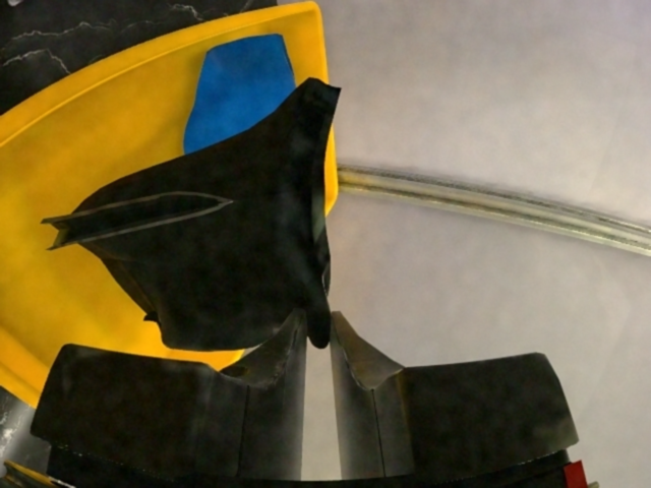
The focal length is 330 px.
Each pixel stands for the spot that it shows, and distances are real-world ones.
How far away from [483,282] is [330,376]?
0.642 ft

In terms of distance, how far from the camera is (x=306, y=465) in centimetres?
22.8

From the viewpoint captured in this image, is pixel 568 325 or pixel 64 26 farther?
pixel 568 325

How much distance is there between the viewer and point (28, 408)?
0.135 m

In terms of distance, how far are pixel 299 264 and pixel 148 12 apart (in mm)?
214

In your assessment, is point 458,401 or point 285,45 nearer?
point 458,401

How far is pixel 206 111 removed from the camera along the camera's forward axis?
22.2 cm

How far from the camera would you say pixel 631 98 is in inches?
9.00

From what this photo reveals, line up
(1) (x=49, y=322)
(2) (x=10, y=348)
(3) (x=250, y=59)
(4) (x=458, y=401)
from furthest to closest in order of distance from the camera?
1. (3) (x=250, y=59)
2. (1) (x=49, y=322)
3. (2) (x=10, y=348)
4. (4) (x=458, y=401)

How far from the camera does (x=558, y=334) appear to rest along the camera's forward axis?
27.3 cm

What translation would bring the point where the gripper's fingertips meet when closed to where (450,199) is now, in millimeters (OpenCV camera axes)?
(161, -83, 252)

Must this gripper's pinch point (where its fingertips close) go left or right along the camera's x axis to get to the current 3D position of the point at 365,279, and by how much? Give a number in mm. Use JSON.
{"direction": "right", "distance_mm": 48}

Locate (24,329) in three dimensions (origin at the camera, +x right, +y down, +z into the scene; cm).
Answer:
(-18.2, 5.2, 13.5)

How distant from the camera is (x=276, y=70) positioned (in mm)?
278

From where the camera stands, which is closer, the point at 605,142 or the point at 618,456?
the point at 618,456

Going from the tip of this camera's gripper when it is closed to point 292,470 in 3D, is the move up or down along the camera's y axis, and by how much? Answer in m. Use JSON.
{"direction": "down", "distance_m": 0.039}

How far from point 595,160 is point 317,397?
0.419 meters

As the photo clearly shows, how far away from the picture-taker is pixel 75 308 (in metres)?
0.172

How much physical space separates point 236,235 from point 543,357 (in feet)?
0.394

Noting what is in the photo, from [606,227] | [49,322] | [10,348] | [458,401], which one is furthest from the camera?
[606,227]

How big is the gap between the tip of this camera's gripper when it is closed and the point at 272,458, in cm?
8.6

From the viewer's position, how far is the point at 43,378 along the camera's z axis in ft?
0.398

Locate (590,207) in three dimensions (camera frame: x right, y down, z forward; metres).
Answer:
(0.364, -0.050, 0.347)

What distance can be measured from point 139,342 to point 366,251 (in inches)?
10.40

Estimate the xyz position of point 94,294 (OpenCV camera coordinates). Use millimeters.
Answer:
(-160, 35, 186)

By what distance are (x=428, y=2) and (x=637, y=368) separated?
452 millimetres

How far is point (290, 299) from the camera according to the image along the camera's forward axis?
137 mm
